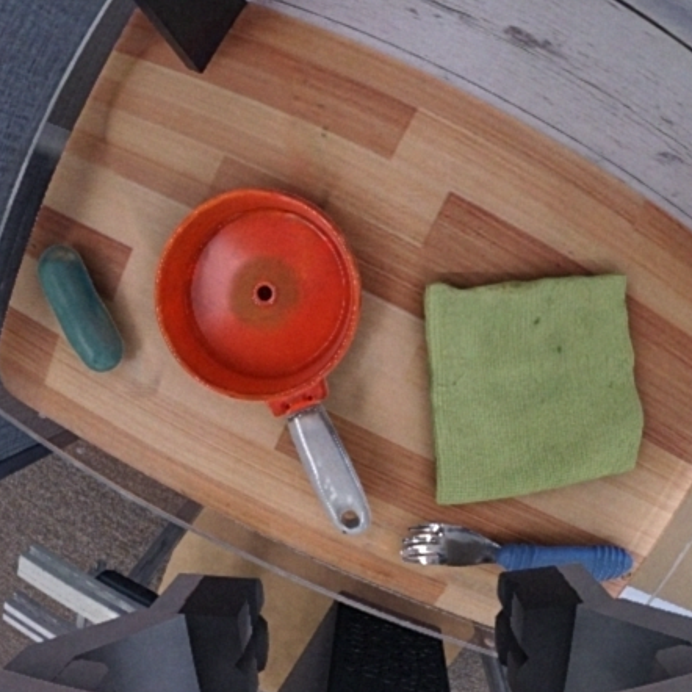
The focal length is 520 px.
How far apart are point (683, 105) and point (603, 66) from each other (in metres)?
0.029

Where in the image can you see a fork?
(468,548)

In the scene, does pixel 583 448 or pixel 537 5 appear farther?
pixel 583 448

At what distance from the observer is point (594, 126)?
18.3cm

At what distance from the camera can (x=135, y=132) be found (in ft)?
0.766

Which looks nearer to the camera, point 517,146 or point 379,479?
point 517,146

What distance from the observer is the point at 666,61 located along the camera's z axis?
11.4 cm

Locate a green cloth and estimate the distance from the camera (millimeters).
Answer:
(519,426), 228 millimeters

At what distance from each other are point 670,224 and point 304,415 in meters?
0.203

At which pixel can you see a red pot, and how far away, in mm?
[238,285], 238 mm

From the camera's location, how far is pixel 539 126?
0.214 metres

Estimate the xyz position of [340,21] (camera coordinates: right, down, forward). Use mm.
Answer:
(-4, -146, 203)

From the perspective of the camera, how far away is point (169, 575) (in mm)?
667

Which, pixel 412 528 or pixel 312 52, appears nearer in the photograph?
pixel 312 52

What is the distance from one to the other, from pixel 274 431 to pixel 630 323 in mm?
184

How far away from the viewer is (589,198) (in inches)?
8.82

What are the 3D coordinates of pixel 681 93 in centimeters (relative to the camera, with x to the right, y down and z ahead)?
(10.2, -8.0, 12.4)

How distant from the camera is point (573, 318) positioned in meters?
0.221

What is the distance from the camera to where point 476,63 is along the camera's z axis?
0.606ft

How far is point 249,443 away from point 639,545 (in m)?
0.224
